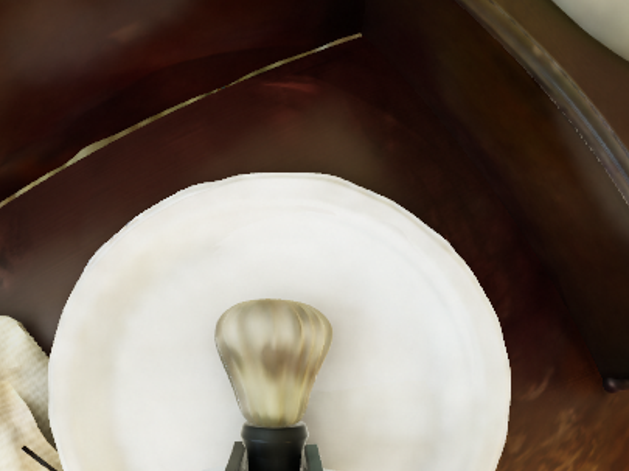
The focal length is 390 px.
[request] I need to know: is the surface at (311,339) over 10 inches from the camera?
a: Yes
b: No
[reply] b
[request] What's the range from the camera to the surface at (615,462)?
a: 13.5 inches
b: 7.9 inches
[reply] b
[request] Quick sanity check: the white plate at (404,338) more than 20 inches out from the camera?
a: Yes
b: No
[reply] b
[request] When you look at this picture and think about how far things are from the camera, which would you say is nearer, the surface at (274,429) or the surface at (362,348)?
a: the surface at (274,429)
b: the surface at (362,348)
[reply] a
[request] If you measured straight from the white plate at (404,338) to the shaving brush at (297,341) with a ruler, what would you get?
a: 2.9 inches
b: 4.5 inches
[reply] a
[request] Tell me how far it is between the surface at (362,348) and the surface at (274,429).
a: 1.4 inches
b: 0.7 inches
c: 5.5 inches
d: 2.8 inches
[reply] d
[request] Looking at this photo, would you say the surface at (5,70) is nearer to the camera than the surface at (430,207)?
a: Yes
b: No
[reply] a
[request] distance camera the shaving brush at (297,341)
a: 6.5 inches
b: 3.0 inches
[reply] a
